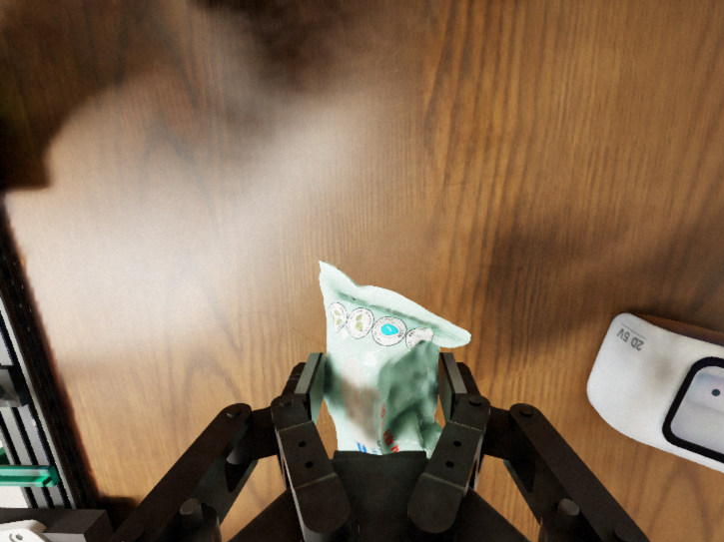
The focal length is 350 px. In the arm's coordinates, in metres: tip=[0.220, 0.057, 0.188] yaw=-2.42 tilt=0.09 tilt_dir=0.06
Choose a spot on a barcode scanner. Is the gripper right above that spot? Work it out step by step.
Barcode scanner: at (675, 376)
Where the gripper would land: (393, 294)
Offset right in the picture ~ 0.204 m
Offset up in the picture ~ -0.039 m
Picture right, in the arm's axes = (cos(yaw), sin(yaw)) = (cos(-2.42), sin(-2.42)) = (-0.751, -0.661)
Picture up, in the arm's axes = (-sin(yaw), cos(yaw)) = (0.661, -0.751)
Move = offset right * picture right + offset up * picture up = 0.204 * (-0.751, -0.661) + (-0.039) * (0.661, -0.751) = (-0.179, -0.106) m
New position = tip + move = (0.220, 0.057) + (-0.179, -0.106) = (0.041, -0.049) m
Length of the move = sqrt((-0.179)**2 + (-0.106)**2) = 0.208 m
Lined up (within 0.02 m)? 0.208 >= 0.02, so no
